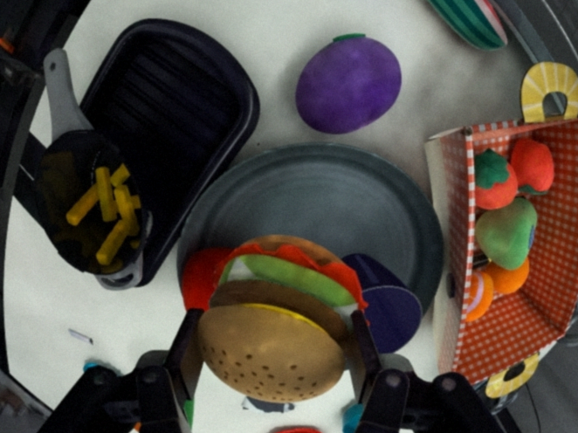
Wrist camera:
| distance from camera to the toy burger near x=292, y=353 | 9.0 centimeters |
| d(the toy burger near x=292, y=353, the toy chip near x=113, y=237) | 20.3 centimeters |
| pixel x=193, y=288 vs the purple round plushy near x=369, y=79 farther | pixel x=193, y=288 |
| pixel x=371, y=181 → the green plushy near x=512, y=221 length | 14.8 centimeters |
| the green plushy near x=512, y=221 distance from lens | 21.4 centimeters |
